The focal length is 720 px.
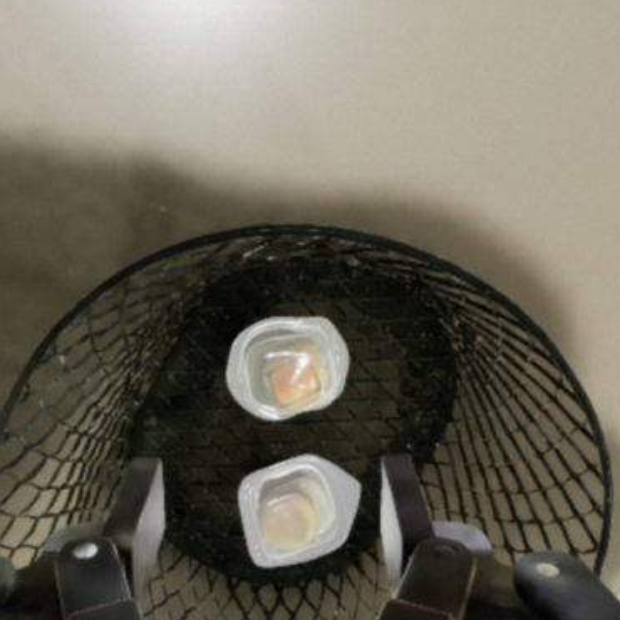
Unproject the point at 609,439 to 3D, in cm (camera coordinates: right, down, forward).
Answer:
(12.5, 5.4, 30.7)

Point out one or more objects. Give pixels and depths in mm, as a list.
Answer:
- small plastic container [299, 354]: 259 mm
- black mesh bin [175, 411]: 296 mm

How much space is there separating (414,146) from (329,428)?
0.394 feet

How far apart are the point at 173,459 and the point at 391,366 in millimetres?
99

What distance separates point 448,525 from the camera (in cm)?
16.1

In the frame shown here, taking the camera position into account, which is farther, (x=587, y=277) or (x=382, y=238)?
(x=587, y=277)

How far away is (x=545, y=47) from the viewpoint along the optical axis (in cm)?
26.1

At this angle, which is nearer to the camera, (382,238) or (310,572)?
(382,238)

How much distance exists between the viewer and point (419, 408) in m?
0.299

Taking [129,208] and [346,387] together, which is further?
[346,387]

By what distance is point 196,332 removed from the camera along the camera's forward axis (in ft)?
0.944

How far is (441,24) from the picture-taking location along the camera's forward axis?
0.258 metres

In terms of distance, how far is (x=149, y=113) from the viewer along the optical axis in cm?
26.6

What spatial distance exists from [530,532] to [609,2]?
8.51 inches

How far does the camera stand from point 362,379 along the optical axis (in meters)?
0.293

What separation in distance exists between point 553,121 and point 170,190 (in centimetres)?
14.7

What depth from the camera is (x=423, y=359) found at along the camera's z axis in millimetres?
291

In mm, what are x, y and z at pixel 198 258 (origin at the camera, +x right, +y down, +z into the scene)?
(-44, -20, 282)
